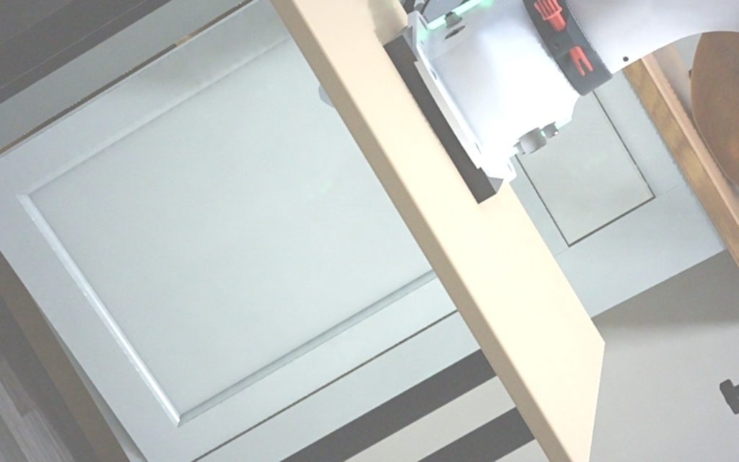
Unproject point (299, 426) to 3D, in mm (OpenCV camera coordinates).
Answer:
(-91, 253, 3692)

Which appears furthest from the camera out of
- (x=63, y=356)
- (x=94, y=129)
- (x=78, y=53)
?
(x=63, y=356)

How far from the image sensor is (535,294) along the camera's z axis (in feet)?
8.714

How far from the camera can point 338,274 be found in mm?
3642

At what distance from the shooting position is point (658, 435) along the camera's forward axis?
14.285 ft

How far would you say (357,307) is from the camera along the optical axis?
3.656 m

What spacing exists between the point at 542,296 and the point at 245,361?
41.34 inches

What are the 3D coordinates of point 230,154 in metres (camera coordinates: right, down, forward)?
(-0.175, -0.097, 3.590)

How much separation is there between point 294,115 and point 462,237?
45.42 inches

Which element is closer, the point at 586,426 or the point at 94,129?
the point at 586,426

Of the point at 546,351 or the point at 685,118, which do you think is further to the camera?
the point at 685,118

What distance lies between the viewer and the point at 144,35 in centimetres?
364.6

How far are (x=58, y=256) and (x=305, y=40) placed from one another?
1.372m

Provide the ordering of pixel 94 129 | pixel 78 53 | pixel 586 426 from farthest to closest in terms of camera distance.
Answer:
pixel 94 129 → pixel 78 53 → pixel 586 426

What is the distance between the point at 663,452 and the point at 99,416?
0.959 meters

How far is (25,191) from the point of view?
3600 mm

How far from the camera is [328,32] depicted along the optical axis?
2.374 m

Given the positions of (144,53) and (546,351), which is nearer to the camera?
(546,351)

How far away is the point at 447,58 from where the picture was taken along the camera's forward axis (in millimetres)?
2627

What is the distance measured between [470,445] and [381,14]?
516 millimetres

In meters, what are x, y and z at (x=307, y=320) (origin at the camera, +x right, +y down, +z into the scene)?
(-0.080, 0.115, 3.662)

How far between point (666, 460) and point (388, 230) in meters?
0.921

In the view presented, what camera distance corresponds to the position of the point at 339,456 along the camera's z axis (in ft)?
9.301
